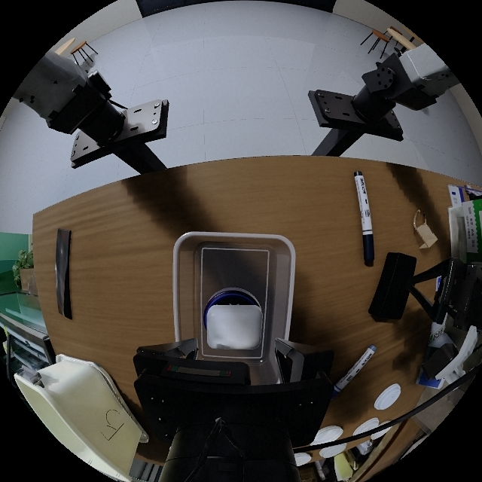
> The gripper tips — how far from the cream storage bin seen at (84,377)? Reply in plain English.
Straight-line range from the fingertips to the cream storage bin seen at (84,377): 32.0cm.
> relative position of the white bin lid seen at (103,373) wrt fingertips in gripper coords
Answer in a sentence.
The three-part move needed to put the fingertips on the white bin lid seen at (103,373) is 26.4cm to the left, 15.2cm down and 6.9cm forward.
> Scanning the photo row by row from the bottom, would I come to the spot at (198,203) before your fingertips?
No.
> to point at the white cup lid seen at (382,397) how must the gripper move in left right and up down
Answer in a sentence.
Relative to where the gripper currently aims, the white cup lid seen at (382,397) lies 33.7cm to the right and 26.0cm down.
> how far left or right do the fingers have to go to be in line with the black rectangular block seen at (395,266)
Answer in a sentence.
Measured sideways from the fingers, the position of the black rectangular block seen at (395,266) is 24.8cm to the right.
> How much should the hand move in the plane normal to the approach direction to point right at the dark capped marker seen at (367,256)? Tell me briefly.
It's 19.5cm to the right and 8.2cm up.
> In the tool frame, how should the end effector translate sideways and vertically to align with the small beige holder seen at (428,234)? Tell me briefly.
You'd move 37.2cm to the right and 11.8cm up.
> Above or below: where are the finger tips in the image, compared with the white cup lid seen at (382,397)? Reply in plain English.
In the image, the finger tips are above the white cup lid seen at (382,397).
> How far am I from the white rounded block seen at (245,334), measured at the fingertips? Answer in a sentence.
The distance from the fingertips to the white rounded block seen at (245,334) is 3.1cm.
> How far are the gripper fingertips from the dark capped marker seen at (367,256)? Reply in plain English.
Straight-line range from the fingertips to the dark capped marker seen at (367,256): 22.4cm.
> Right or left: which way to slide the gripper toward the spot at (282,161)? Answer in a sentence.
The lateral correction needed for the spot at (282,161) is to the right.
